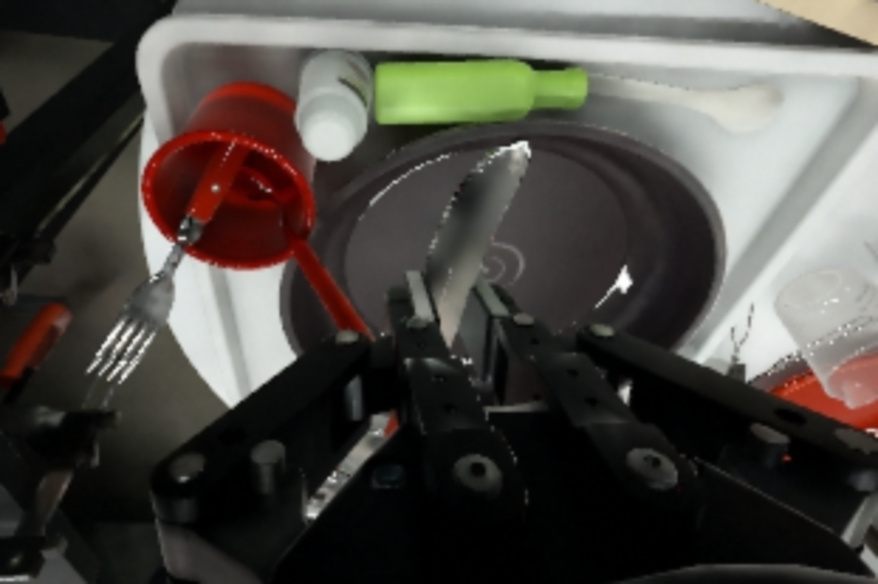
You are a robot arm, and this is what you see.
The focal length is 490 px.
6.8 cm: is the green bottle wider than that? Answer in JSON.
Answer: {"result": false}
Of the two, the spoon and the knife, which one is farther back? Answer in JSON.
Answer: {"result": "spoon"}
depth of the green bottle
(in cm) Answer in JSON.
Answer: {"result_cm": 26}
